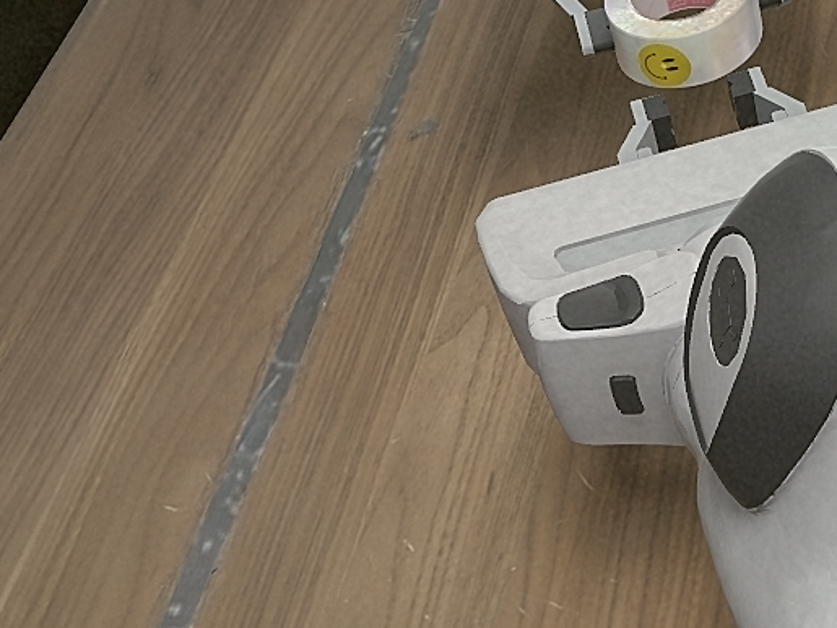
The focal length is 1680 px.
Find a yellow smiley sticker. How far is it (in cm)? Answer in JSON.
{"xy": [665, 65], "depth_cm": 72.6}
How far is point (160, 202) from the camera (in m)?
1.002
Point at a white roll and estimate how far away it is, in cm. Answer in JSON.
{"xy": [712, 31], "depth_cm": 71.5}
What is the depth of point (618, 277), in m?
0.601
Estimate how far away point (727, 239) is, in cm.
49.0
